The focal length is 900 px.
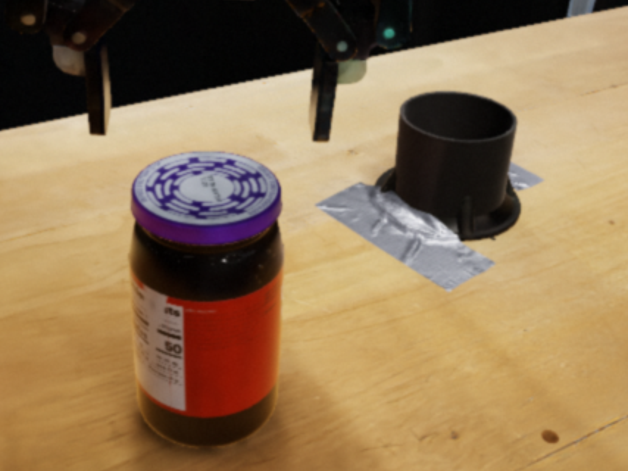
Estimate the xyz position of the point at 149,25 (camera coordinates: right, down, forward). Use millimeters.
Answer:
(-175, -222, 954)

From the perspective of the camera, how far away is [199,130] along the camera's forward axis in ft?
2.350

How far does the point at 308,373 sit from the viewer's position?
1.614 feet

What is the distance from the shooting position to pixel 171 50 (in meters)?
0.974

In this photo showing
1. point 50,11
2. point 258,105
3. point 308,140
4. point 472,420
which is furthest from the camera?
point 258,105

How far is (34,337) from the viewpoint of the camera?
50.3 cm

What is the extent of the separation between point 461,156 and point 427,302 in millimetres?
102

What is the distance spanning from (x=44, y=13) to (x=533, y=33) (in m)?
0.693

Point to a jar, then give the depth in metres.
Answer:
[218, 392], 0.416 metres

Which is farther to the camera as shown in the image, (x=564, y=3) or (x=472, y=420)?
(x=564, y=3)

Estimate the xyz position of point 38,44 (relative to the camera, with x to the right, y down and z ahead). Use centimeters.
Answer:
(-28.3, -19.6, 92.4)

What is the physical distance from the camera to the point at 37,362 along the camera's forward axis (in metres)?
0.487

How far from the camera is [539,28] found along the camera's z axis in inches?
37.13

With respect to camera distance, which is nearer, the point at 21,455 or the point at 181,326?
the point at 181,326

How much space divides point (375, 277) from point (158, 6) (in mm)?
503

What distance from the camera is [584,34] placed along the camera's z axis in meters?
0.936

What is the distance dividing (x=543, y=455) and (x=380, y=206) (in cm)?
23.0

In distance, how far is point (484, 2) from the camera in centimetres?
123.7

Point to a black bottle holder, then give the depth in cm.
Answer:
(439, 189), 60.2 cm
